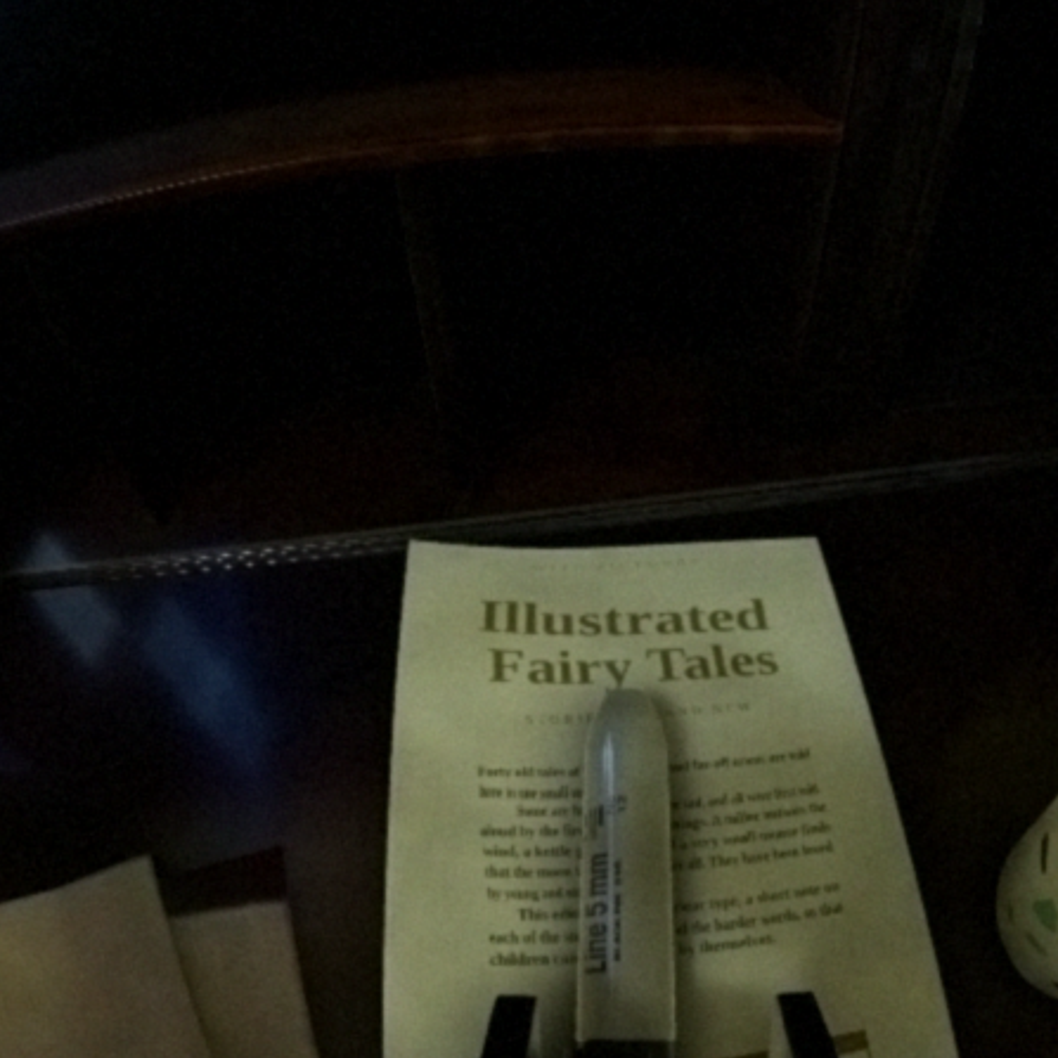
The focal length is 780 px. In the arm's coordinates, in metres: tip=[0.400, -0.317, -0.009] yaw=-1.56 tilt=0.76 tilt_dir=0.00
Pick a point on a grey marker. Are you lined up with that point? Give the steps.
Grey marker: pixel (607, 959)
Where the gripper would land if lowered straight down: (651, 1036)
Offset right in the picture: about -0.009 m
Offset up in the picture: about 0.016 m
Picture right, in the arm's axes = (cos(yaw), sin(yaw)) = (cos(-1.56), sin(-1.56)) = (0.011, -1.000)
Picture up, in the arm's axes = (-sin(yaw), cos(yaw)) = (1.000, 0.011)
Move = offset right * picture right + offset up * picture up = -0.009 * (0.011, -1.000) + 0.016 * (1.000, 0.011) = (0.016, 0.009) m
New position = tip + move = (0.400, -0.317) + (0.016, 0.009) = (0.416, -0.308) m
Distance to move = sqrt(0.016^2 + 0.009^2) = 0.018 m
Lined up (within 0.02 m)? 0.018 < 0.02, so yes
